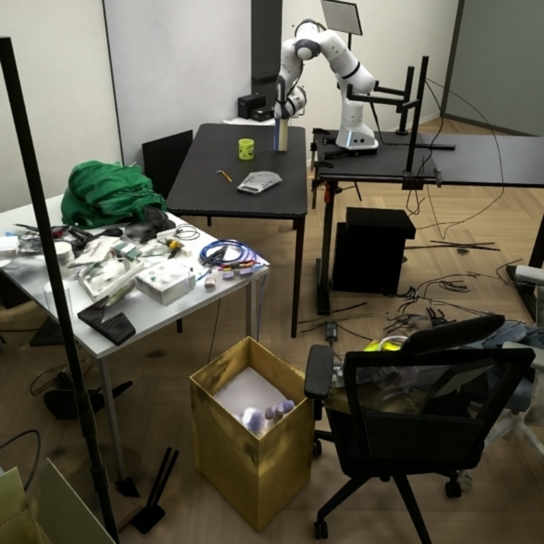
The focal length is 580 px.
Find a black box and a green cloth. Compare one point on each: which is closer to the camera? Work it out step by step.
Black box: pixel (245, 102), depth ~ 430.0 cm
Green cloth: pixel (95, 195), depth ~ 261.4 cm
Depths: 261.4 < 430.0
Answer: green cloth
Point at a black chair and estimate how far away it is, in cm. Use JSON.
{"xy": [349, 424], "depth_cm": 203.1}
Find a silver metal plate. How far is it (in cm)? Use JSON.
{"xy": [253, 183], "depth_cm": 301.2}
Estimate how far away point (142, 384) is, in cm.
285.2
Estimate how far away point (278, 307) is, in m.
3.433
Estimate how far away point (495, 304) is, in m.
3.506
